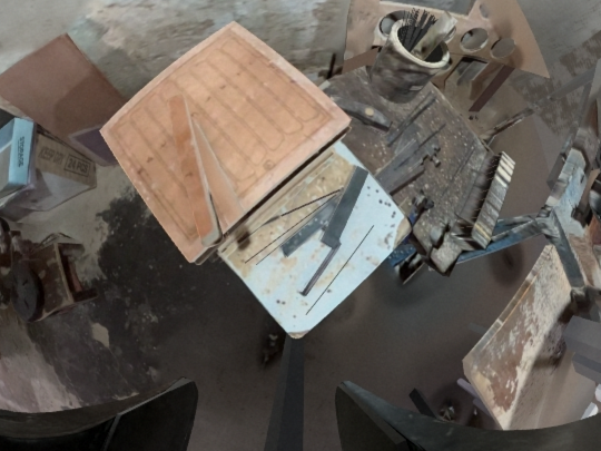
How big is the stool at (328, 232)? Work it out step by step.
Real span: about 26.7 cm
Edges: (259, 302), (378, 182)
Apparent span = sqrt((378 - 259)^2 + (302 - 182)^2) = 169 px
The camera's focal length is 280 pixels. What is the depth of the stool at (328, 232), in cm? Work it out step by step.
Depth = focal length * real span / apparent span = 280 * 26.7 / 169 = 44.2 cm
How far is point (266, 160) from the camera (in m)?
0.29
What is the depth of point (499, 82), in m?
0.78
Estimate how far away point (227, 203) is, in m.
0.29
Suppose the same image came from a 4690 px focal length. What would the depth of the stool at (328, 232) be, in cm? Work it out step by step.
Depth = focal length * real span / apparent span = 4690 * 26.7 / 169 = 741.0 cm
